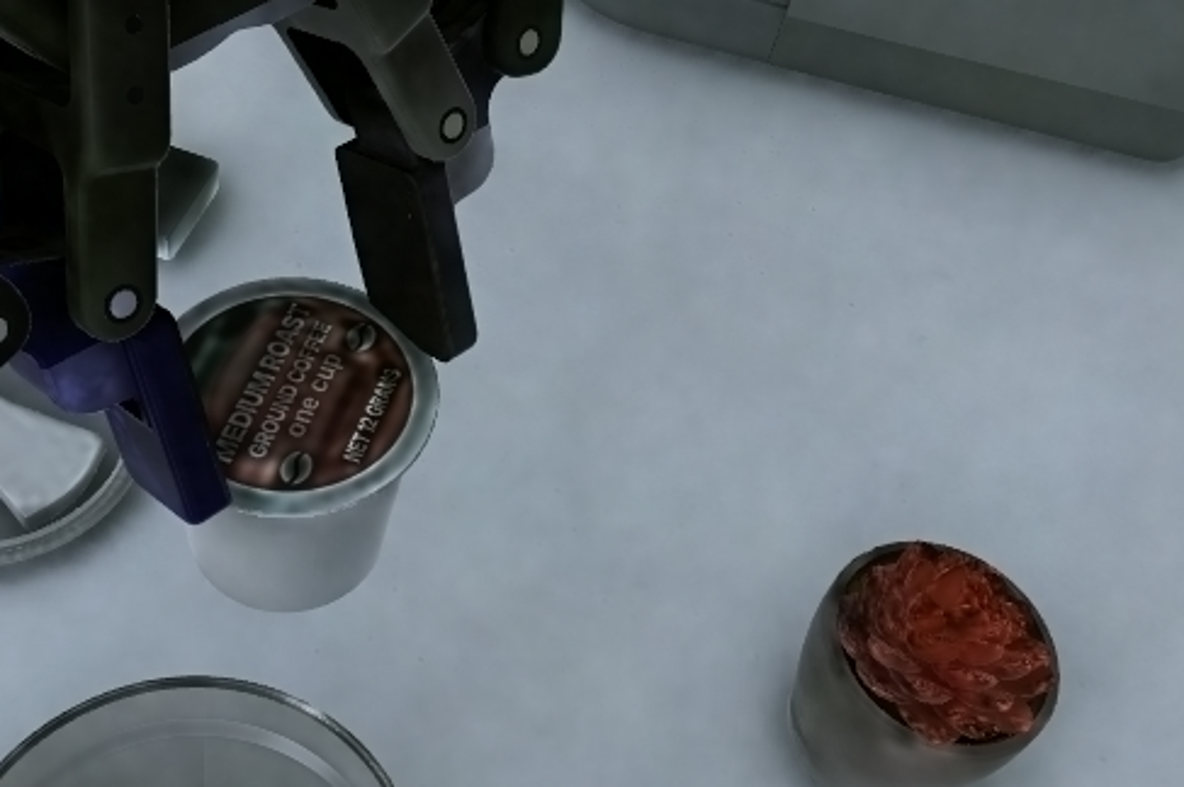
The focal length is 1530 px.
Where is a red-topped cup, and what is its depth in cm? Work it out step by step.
Pixel: (878, 674)
Edge pixels: (814, 776), (1011, 580)
Size in the image = sqrt((1011 - 814)^2 + (776 - 580)^2) = 278 px
Physical size: about 7.5 cm
Distance from the camera = focal length * physical size / size in the image = 1530 * 7.5 / 278 = 41.3 cm
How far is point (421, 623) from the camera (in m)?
0.435
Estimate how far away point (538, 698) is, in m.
0.424
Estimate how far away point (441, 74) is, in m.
0.233
